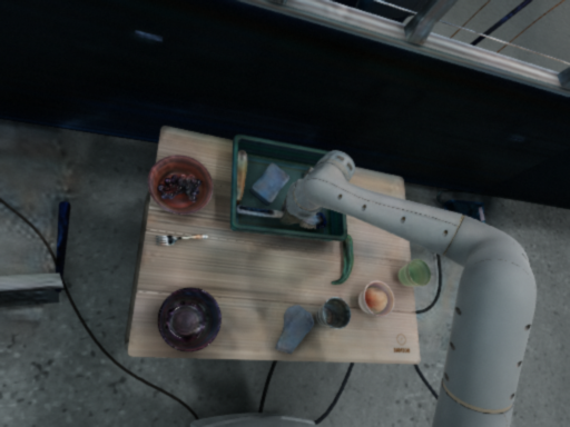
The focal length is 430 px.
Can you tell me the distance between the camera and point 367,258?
50.10 inches

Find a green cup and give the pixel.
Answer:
(413,275)

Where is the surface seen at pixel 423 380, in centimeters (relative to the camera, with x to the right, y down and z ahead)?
(54.6, 66.0, 170.9)

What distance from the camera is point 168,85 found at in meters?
1.312

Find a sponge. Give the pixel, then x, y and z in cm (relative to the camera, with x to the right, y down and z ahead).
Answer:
[267, 180], at (-4.8, -9.1, 119.8)

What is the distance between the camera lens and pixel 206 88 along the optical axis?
1.333 metres

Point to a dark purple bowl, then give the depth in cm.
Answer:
(196,318), 102.6 cm

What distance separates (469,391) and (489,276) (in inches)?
7.49

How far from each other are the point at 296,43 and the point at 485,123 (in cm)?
82.0

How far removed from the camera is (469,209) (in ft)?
6.716

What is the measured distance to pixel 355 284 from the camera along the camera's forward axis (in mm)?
1228

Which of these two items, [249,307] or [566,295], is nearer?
[249,307]

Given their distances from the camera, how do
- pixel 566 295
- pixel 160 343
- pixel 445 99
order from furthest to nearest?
1. pixel 566 295
2. pixel 445 99
3. pixel 160 343

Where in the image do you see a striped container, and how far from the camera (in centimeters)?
(334, 308), 115.2 centimeters

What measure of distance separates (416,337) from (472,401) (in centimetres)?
57.1

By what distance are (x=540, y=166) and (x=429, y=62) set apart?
3.282 ft

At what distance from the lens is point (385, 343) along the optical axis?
3.942ft

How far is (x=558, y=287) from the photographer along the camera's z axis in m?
2.185

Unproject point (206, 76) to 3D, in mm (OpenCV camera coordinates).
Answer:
(-231, -405, 1279)

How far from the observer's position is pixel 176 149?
116.0 cm

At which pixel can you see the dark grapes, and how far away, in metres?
[174, 188], 1.076 metres

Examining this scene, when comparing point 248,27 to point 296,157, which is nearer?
point 248,27

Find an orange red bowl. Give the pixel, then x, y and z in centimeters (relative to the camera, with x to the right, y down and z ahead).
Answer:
(168,165), at (-29.7, -12.3, 110.6)
